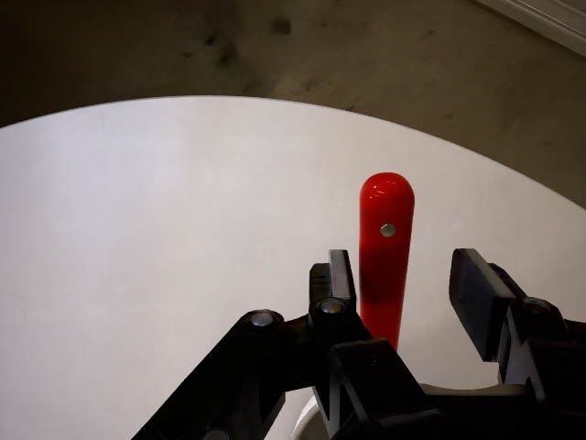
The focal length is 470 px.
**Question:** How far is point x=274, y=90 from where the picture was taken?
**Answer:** 1208 mm

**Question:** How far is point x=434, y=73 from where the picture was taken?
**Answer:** 1195 mm

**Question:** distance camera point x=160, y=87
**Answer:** 1231 mm

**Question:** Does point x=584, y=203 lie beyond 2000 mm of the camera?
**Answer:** no

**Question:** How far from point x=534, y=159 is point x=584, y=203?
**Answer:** 147 mm

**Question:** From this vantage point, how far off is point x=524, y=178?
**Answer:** 324 mm

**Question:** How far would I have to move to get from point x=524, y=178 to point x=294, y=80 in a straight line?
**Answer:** 963 mm

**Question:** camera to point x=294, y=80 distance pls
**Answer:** 1213 mm

